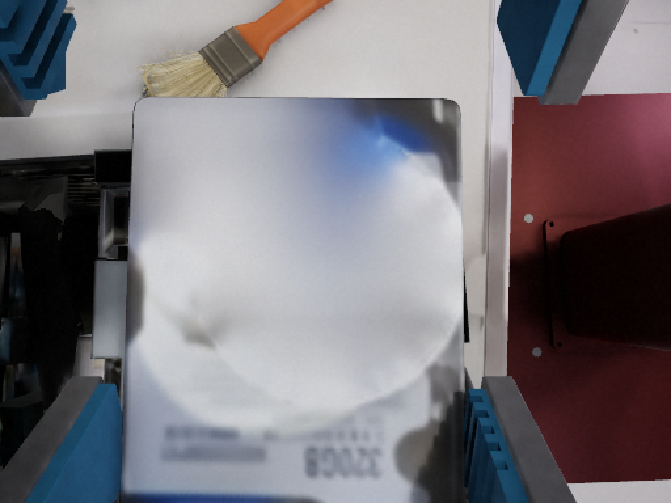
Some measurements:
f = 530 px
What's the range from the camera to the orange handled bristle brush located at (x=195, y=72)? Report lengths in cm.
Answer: Approximately 28.1cm.
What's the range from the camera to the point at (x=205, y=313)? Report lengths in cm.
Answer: Approximately 11.0cm.
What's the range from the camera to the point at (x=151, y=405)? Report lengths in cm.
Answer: Approximately 10.8cm.
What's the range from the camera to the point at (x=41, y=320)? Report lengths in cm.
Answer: Approximately 21.5cm.
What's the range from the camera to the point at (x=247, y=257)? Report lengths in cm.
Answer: Approximately 11.1cm.
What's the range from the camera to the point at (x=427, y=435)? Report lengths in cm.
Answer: Approximately 10.8cm.
